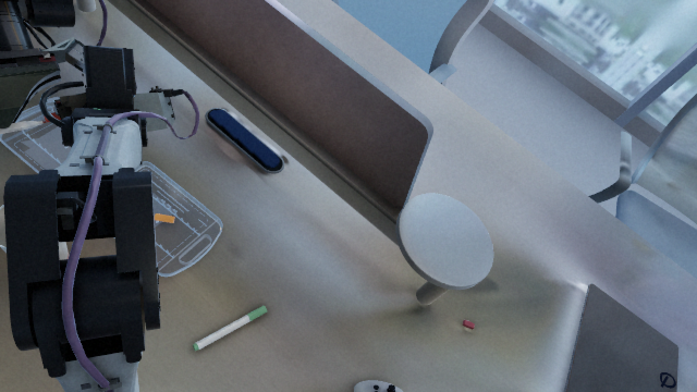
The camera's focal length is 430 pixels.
- Distance of the white marker at [217, 337] from camera < 0.3 m?
- no
- Where along the depth axis is point [365, 57], counting from the camera? Answer in a sentence.
- That's 1.217 m.
- What's the range from the camera to point [422, 230]? Tell me briefly.
- 0.745 m, roughly.
- Estimate how far from the lens point [402, 62] is. Answer in a sentence.
- That's 1.259 m.
- I want the depth gap: how far behind point [135, 302] is point [43, 4]? Answer in a sentence.
- It's 0.354 m farther away.
- Say the depth of point [242, 227]. Tell me briefly.
- Approximately 0.806 m.
- camera to point [497, 387] distance pls
Tell me briefly.
- 0.791 m.
